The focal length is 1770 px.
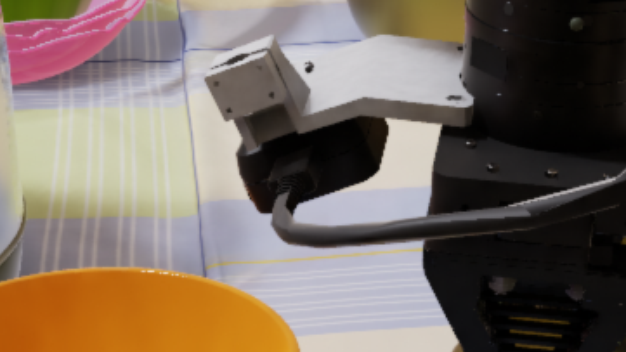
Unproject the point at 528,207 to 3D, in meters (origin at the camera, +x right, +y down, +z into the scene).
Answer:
(0.051, 0.007, 0.423)

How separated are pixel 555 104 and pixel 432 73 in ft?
0.15

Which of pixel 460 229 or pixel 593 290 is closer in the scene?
pixel 460 229

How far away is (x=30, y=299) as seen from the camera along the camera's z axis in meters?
0.66

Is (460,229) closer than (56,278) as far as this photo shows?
Yes

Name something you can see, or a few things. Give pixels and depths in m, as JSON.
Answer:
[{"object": "pink plate", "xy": [42, 59], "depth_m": 1.025}]

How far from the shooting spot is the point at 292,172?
1.696ft

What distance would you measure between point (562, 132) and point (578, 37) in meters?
0.03

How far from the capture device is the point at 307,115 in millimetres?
517

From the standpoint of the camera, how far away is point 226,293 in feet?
2.12

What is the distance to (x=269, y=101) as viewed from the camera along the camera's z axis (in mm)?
509

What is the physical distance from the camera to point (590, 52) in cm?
48.7

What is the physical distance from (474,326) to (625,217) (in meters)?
0.06

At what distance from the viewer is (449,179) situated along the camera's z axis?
485mm

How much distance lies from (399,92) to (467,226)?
91 millimetres

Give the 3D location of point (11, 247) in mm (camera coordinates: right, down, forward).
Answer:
(-133, 31, 776)

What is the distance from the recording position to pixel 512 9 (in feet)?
1.60

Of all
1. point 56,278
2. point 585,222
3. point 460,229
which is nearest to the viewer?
point 460,229
